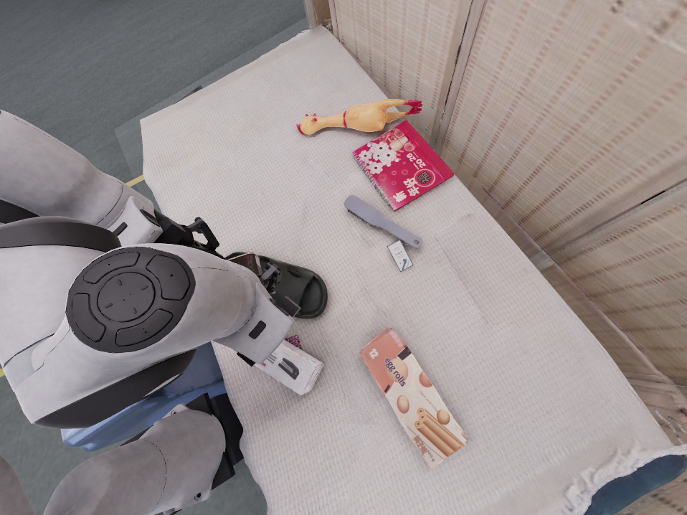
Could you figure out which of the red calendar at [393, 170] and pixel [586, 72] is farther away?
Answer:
the red calendar at [393, 170]
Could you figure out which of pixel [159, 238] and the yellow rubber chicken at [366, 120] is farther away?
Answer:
the yellow rubber chicken at [366, 120]
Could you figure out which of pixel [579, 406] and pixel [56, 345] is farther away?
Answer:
pixel [579, 406]
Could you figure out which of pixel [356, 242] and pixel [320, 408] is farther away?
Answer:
pixel [356, 242]
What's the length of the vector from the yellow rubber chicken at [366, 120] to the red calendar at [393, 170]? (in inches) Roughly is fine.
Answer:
6 inches
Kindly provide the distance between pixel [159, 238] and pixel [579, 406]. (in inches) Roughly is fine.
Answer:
30 inches
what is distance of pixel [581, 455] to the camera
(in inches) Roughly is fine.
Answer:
19 inches
